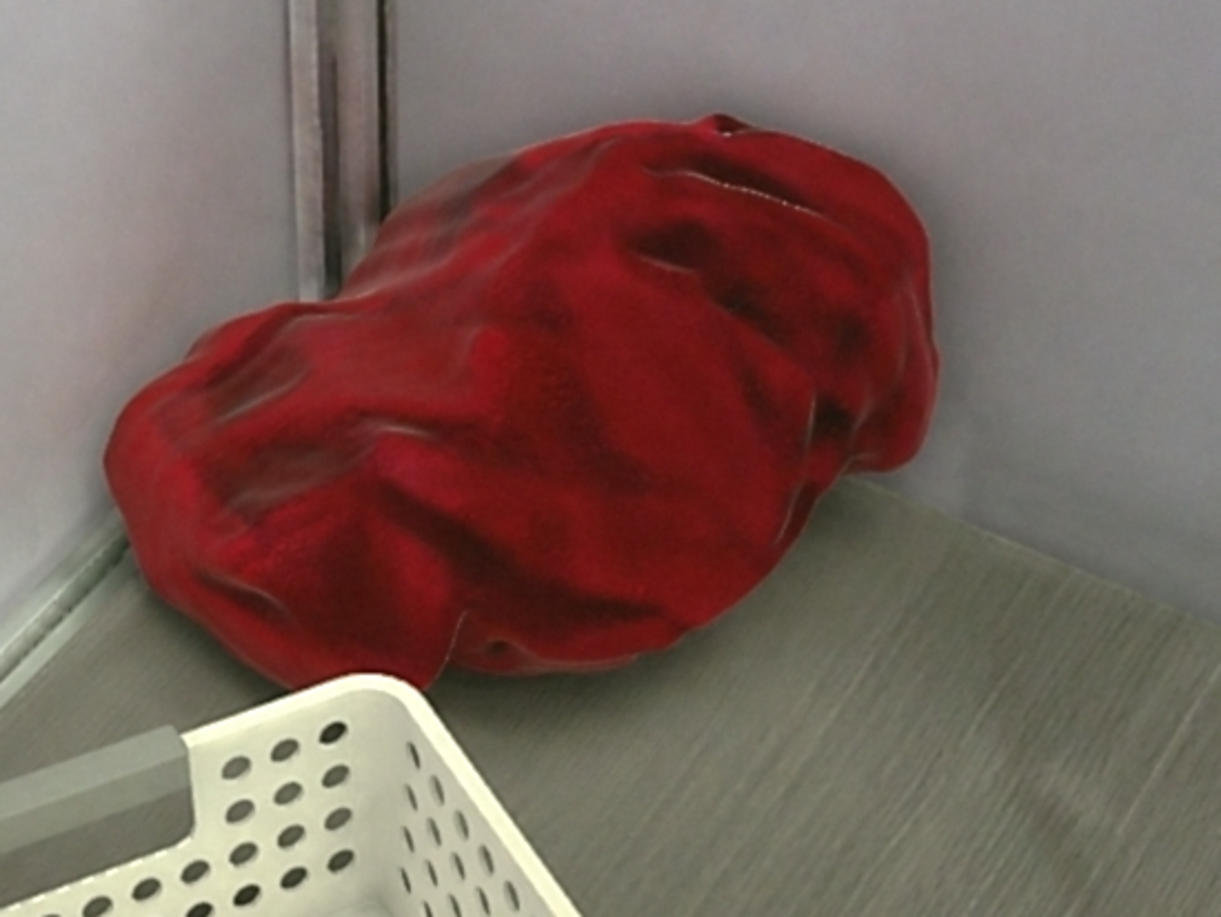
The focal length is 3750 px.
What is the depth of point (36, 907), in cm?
104.3
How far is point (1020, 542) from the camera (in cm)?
123.3
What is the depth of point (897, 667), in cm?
118.8
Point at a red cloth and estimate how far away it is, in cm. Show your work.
Pixel: (469, 385)
Edge pixels: (211, 636), (899, 188)
Span in pixels = √((899 - 211)² + (636 - 188)²) = 821 px
Physical span ≈ 25.5 cm
Depth = focal length × physical span / span in pixels = 3750 × 25.5 / 821 = 116.5 cm
